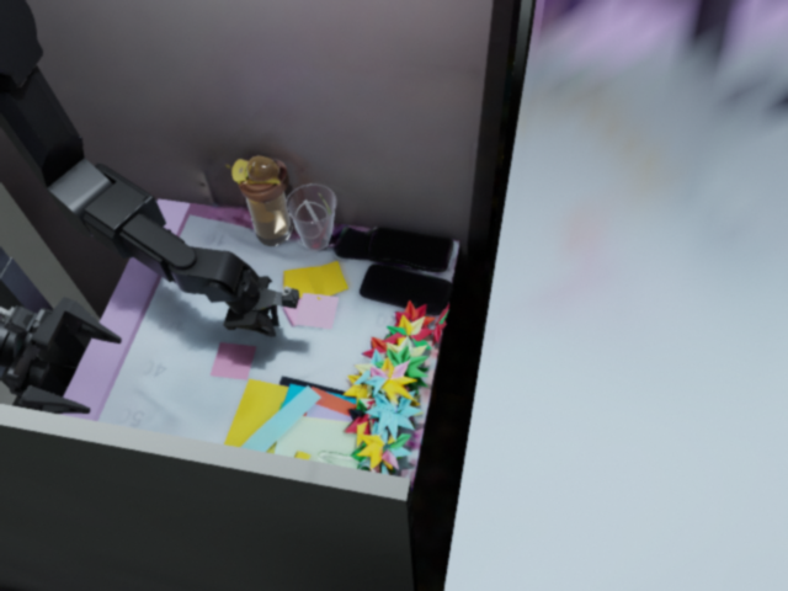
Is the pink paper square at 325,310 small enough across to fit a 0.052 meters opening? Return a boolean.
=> false
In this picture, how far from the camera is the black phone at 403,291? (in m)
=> The z-distance from the camera to the black phone at 403,291 is 1.5 meters.
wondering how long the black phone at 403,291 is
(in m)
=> From one end to the other, the black phone at 403,291 is roughly 0.2 meters.
